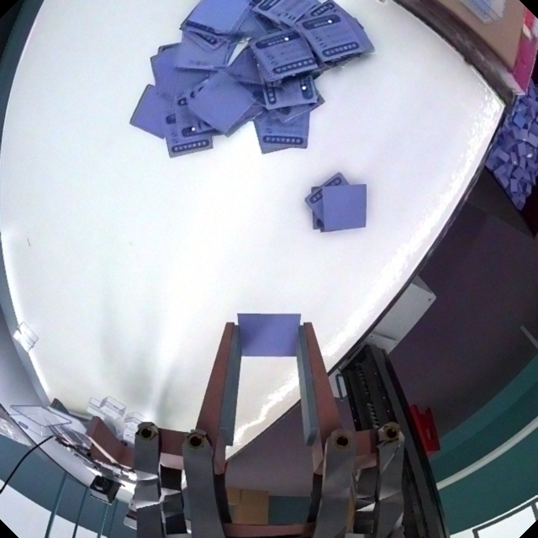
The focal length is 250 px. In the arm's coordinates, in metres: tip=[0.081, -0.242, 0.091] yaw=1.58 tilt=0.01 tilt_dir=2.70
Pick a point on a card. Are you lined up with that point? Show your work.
Card: pixel (282, 55)
Going straight down, the gripper lands at: (268, 268)
Offset right in the image ≈ 0.007 m
Offset up in the image ≈ 0.153 m
Image right, in the arm's axes = (cos(yaw), sin(yaw)) = (cos(1.58), sin(1.58)) = (-0.009, 1.000)
Image up, in the arm's axes = (-sin(yaw), cos(yaw)) = (-1.000, -0.009)
Move = offset right · image right + offset up · image up = 0.007 · (-0.009, 1.000) + 0.153 · (-1.000, -0.009) = (-0.153, 0.006) m
Target = tip + move = (0.081, -0.242) + (-0.153, 0.006) = (-0.072, -0.236) m
Length of the move = √((-0.153)² + 0.006²) = 0.153 m
Lined up (within 0.02 m)? 0.153 ≥ 0.02, so no
